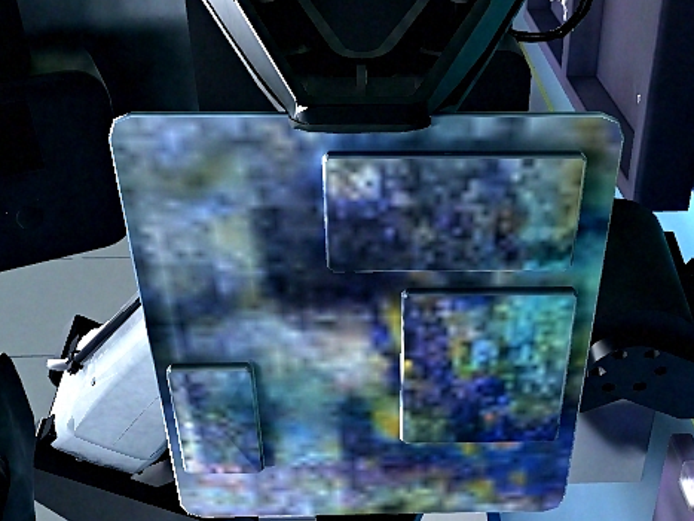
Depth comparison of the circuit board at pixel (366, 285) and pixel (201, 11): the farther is pixel (201, 11).
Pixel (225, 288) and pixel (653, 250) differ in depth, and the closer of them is pixel (225, 288).
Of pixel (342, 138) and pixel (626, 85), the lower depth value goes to pixel (342, 138).
